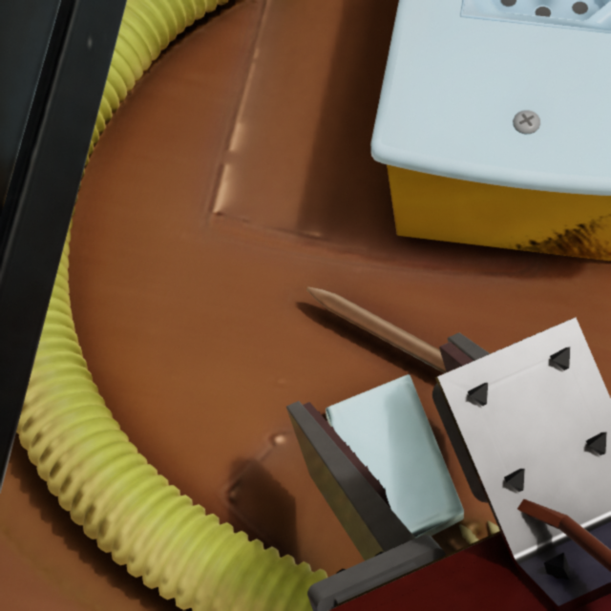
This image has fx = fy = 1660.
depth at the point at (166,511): 40.3 centimetres
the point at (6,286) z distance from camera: 23.7 centimetres
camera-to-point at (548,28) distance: 43.1 centimetres
